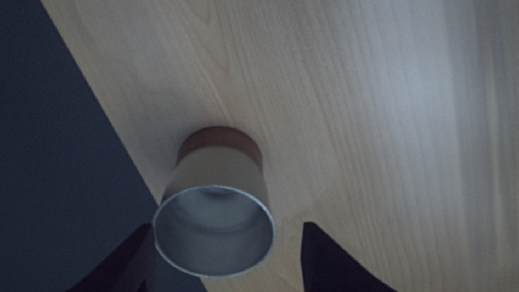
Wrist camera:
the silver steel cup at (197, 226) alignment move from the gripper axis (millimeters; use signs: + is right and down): -24, 128
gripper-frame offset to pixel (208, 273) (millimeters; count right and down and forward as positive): -15, 135, 112
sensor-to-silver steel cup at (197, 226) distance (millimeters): 310
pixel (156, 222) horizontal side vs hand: left
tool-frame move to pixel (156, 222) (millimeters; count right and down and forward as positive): -47, 94, 117
